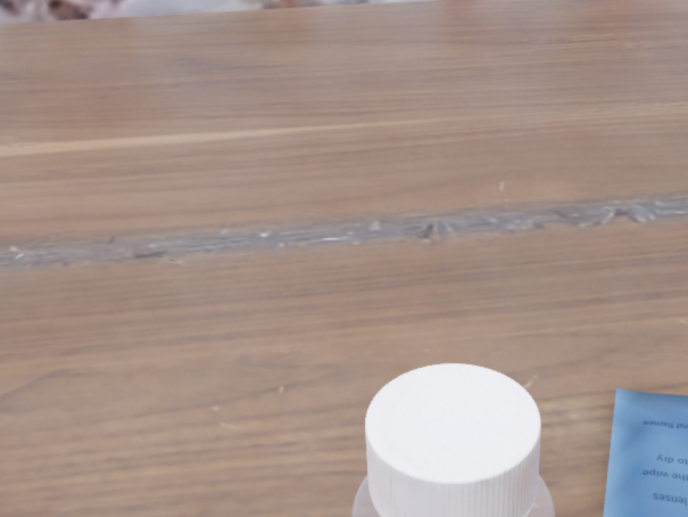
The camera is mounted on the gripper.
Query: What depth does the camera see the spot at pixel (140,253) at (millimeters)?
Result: 433 mm or so.
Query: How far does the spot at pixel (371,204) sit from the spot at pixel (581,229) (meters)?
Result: Close to 0.091 m.
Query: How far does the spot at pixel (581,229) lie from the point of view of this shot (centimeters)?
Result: 42.8 cm.
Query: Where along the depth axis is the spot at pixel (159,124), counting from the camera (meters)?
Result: 0.532 m or so.
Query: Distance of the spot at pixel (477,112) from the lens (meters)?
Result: Around 0.525 m.
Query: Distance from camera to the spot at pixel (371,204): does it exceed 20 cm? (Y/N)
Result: Y
